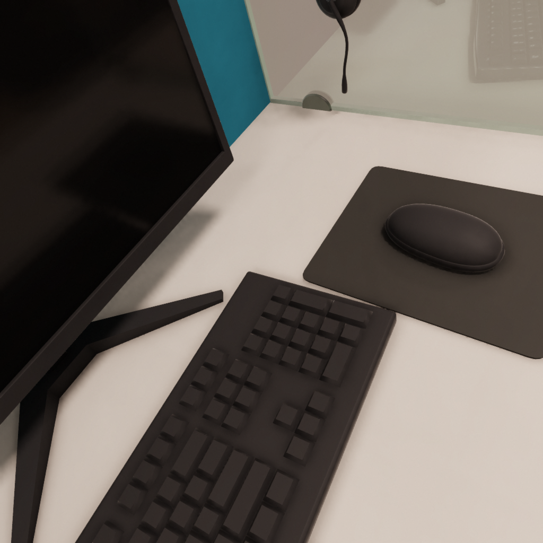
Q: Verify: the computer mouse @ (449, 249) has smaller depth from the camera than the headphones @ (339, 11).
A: yes
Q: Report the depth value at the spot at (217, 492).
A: About 32.3 cm from the camera.
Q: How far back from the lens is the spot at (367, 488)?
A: It's 32.2 cm away.
